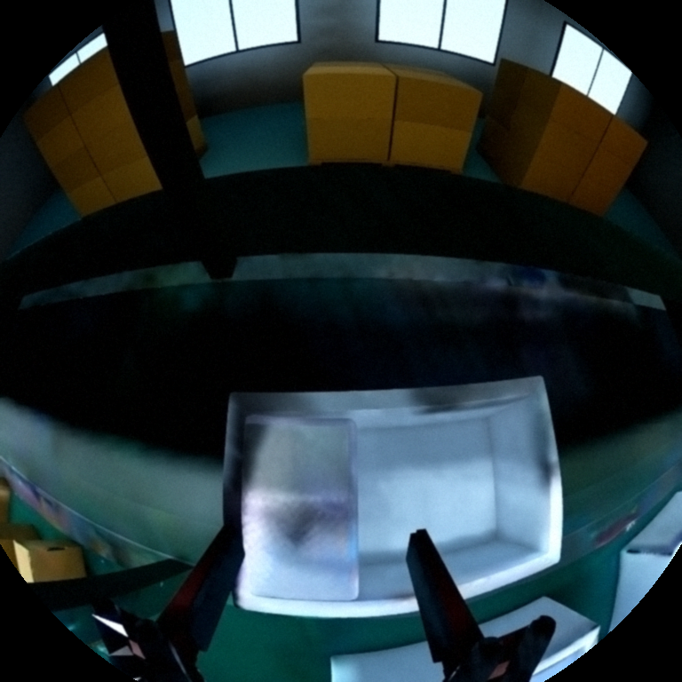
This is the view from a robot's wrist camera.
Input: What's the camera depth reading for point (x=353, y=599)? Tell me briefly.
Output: Around 128 mm.
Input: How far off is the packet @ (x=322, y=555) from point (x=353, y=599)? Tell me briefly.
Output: It comes to 44 mm.
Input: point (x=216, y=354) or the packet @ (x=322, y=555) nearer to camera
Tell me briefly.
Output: The packet @ (x=322, y=555) is the nearer one.
